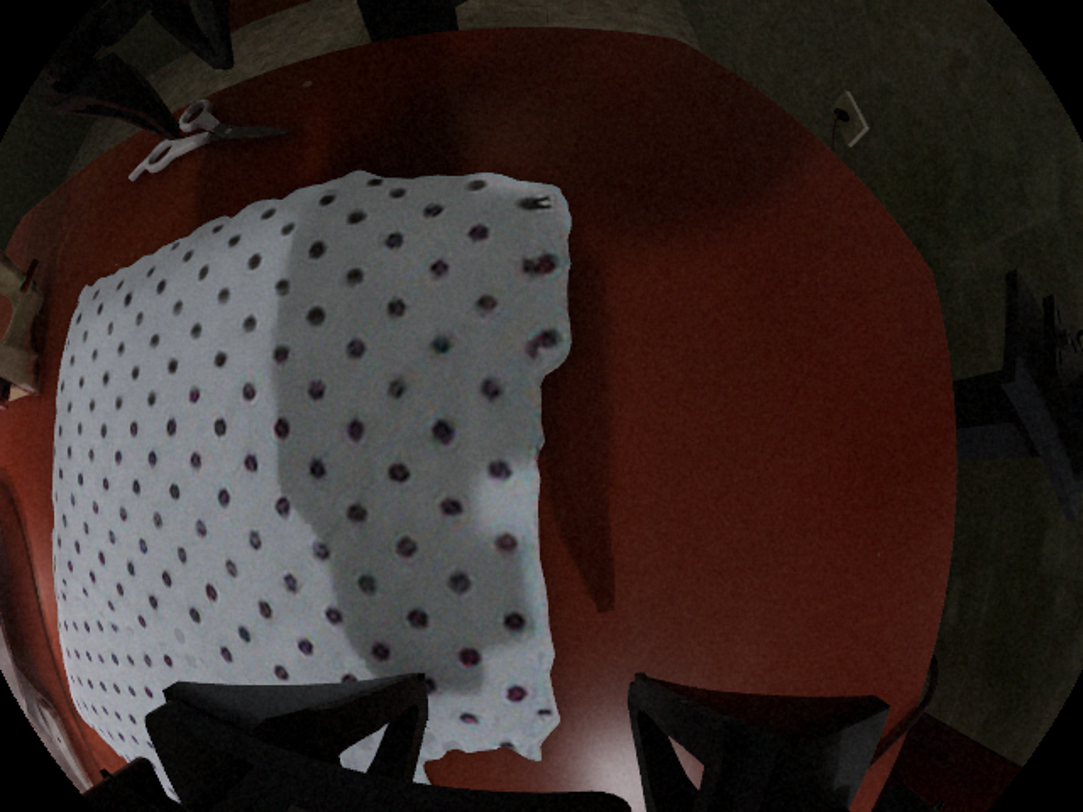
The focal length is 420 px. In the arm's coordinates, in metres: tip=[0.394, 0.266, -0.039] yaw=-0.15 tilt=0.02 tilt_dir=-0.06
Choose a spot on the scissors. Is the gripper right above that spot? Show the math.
Scissors: at (149, 164)
Spot straight below the gripper: (528, 666)
Gap right in the picture ≈ -0.241 m
Gap up in the picture ≈ 0.239 m
Picture right, in the arm's axes = (cos(yaw), sin(yaw)) = (cos(-0.15), sin(-0.15)) = (0.989, -0.149)
Picture up, in the arm's axes = (-sin(yaw), cos(yaw)) = (0.149, 0.989)
Move = gap right × picture right + gap up × picture up = -0.241 × (0.989, -0.149) + 0.239 × (0.149, 0.989) = (-0.203, 0.272) m
Goal = tip + move = (0.394, 0.266) + (-0.203, 0.272) = (0.191, 0.538) m
Length of the move = √((-0.203)² + 0.272²) = 0.339 m
Lined up (within 0.02 m)? 0.339 ≥ 0.02, so no
